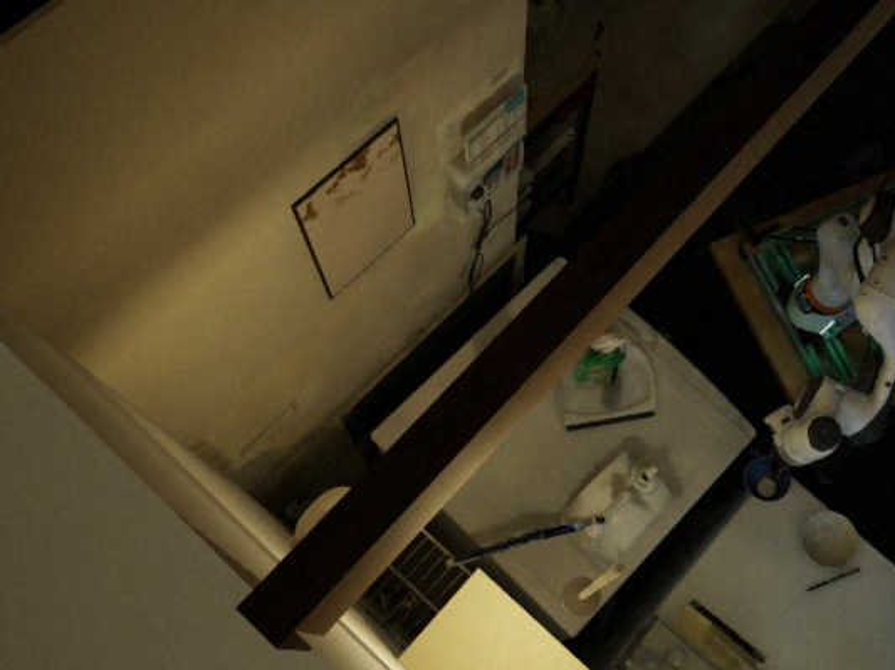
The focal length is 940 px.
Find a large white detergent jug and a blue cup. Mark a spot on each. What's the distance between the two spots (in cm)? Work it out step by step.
Large white detergent jug: at (638, 494), depth: about 205.8 cm
Blue cup: at (753, 474), depth: about 224.2 cm
Gap across the image: about 29.3 cm
Depth gap = 224.2 - 205.8 = 18.4 cm
Total distance = sqrt(gap across the image^2 + depth gap^2) = sqrt(29.3^2 + 18.4^2) = 34.6 cm
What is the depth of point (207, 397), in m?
1.703
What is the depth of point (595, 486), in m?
2.065
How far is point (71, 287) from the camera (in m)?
1.189
